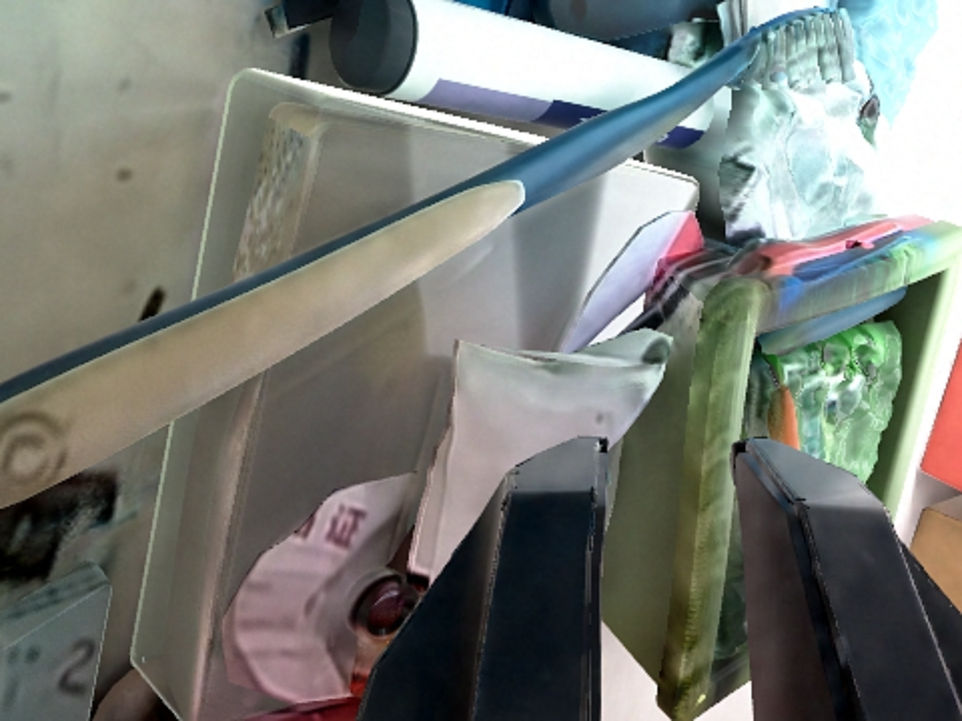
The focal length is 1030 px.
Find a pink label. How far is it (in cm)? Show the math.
Location: (357, 537)
Endpoints: (272, 698), (343, 487)
Apparent size = sqrt((343 - 272)^2 + (698 - 487)^2) = 223 px
True size: about 4.1 cm
Depth = focal length * true size / apparent size = 1030 * 4.1 / 223 = 18.9 cm
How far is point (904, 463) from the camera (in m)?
0.27
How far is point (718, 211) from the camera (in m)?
0.23
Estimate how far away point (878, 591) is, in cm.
6.8
